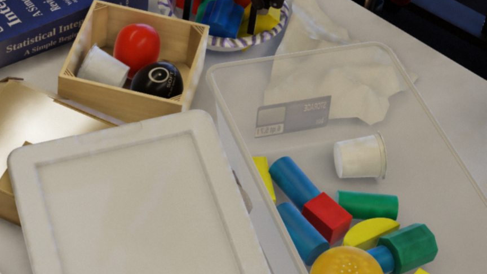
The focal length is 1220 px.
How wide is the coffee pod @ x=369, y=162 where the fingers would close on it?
0.04 meters
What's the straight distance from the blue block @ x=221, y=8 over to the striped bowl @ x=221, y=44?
0.04 meters
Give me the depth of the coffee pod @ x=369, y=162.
1.25 meters
